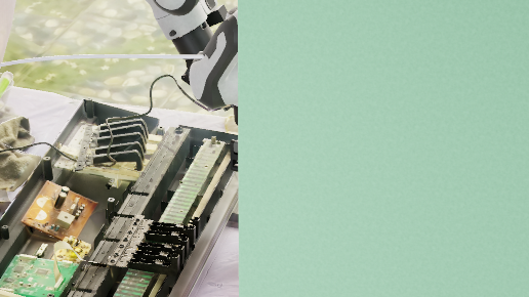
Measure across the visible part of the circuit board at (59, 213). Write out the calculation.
Real span ≈ 10.6 cm
Opposite edges: (35, 198), (82, 228)
Apparent span = √((82 - 35)² + (228 - 198)²) = 56 px
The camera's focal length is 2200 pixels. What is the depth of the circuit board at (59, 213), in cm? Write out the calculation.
Distance = focal length · real span / apparent span = 2200 · 10.6 / 56 = 416.4 cm
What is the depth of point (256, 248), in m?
2.26
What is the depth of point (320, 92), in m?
2.13
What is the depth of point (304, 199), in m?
2.21
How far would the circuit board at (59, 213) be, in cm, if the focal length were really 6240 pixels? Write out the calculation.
Distance = focal length · real span / apparent span = 6240 · 10.6 / 56 = 1181.1 cm
